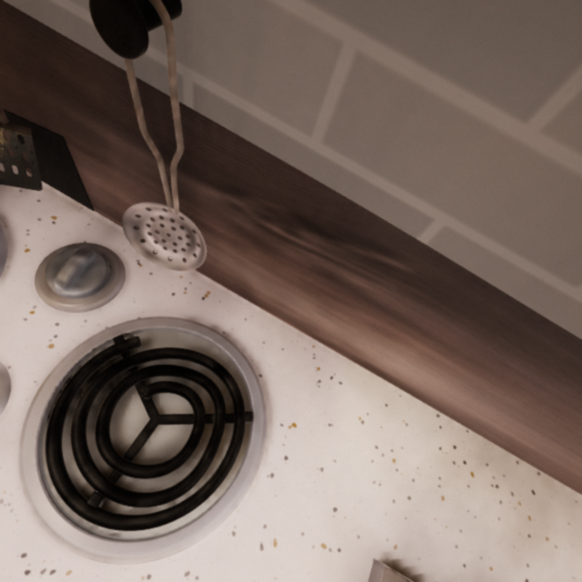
Depth reading at the stove knob at column 83, row 268? Roughly is fine. Answer: 22 cm.
Need depth of the silver metal utensil at column 145, row 251 from the camera. Roughly is fine. Answer: 22 cm.
What's the camera depth reading for pixel column 125, row 536? Roughly is fine. Answer: 17 cm.
how far past pixel column 193, row 552 is pixel column 463, row 459, depth-wise
Roughly is fine. Answer: 6 cm.
From where this photo was taken, how far away is pixel column 555, row 502? Roughly is fine. Answer: 24 cm.
Camera distance of pixel column 266, row 518? Roughly is fine. Answer: 19 cm.
Are the camera and pixel column 111, row 439 separated by more than 30 cm? Reply YES or NO. Answer: NO.
